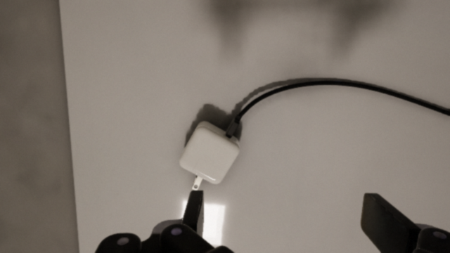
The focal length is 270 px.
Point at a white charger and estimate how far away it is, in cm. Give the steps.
Pixel: (216, 154)
Endpoints: (185, 146), (227, 170)
Apparent size = √((227 - 185)² + (170 - 146)²) = 48 px
Physical size ≈ 4.5 cm
Depth = focal length · physical size / apparent size = 270 · 4.5 / 48 = 25.3 cm
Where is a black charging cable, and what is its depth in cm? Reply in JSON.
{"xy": [270, 93], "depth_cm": 24.9}
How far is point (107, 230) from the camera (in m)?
0.295
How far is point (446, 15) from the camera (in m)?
0.242
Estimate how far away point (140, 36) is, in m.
0.249
